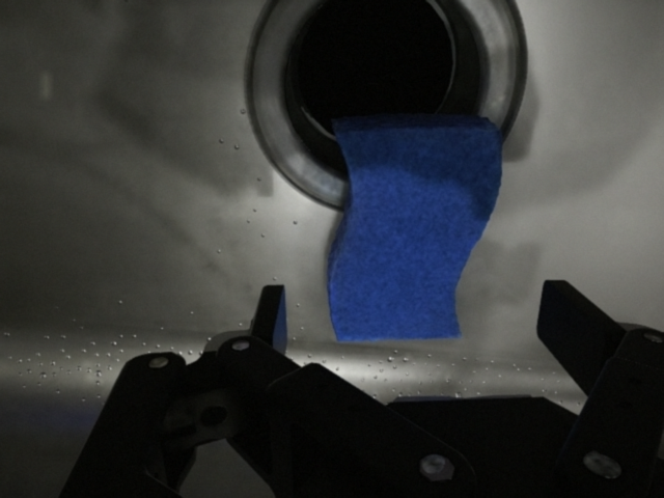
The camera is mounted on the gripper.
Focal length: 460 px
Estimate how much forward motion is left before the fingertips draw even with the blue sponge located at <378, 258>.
About 0.048 m.
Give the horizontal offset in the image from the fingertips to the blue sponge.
0.005 m to the left.
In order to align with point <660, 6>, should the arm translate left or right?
Right.
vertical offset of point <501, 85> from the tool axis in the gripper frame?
0.072 m up.
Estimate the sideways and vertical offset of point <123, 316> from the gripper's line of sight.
0.141 m to the left; 0.048 m down.
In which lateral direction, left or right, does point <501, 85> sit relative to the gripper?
Right.
